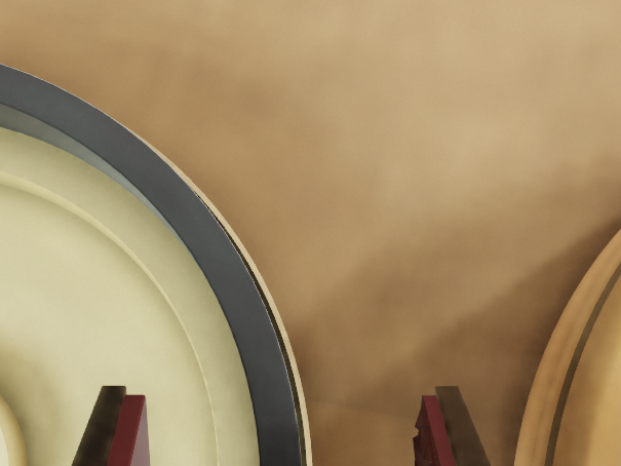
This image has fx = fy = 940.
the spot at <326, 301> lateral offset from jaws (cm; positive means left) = -1
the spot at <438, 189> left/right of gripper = right
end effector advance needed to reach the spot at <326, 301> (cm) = 6
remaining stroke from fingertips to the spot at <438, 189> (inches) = 3
